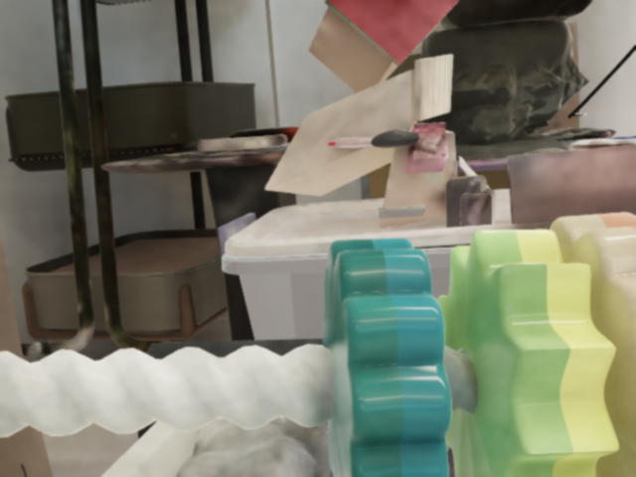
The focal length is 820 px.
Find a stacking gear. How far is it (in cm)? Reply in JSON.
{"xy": [371, 361], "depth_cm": 24.8}
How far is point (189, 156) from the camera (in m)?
1.056
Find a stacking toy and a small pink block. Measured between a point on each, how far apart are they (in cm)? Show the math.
Stacking toy: at (67, 392), depth ≈ 26.8 cm
Small pink block: at (432, 142), depth ≈ 79.4 cm
Difference across the image ≈ 24.2 cm
Depth difference = 79.4 - 26.8 = 52.6 cm
Distance = sqrt(difference across the image^2 + depth difference^2) = sqrt(24.2^2 + 52.6^2) = 57.9 cm
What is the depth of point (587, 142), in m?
0.681
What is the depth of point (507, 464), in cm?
26.1
